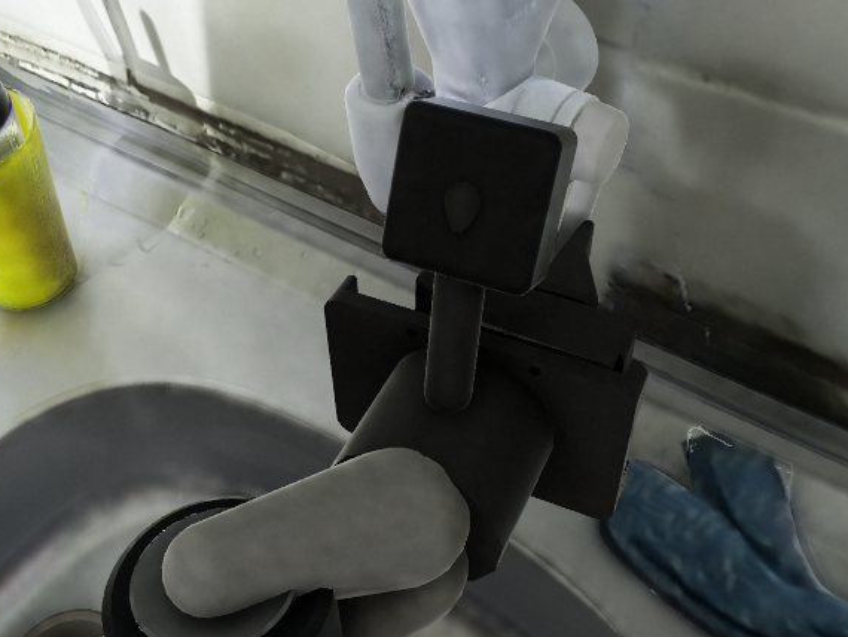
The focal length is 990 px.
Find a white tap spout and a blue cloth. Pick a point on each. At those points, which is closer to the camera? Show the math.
White tap spout: at (390, 79), depth: about 31.4 cm
Blue cloth: at (728, 529), depth: about 44.8 cm
Comparison: 31.4 < 44.8
Closer to the camera: white tap spout
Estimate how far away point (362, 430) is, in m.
0.288
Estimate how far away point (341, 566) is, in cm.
24.7
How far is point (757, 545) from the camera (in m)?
0.442
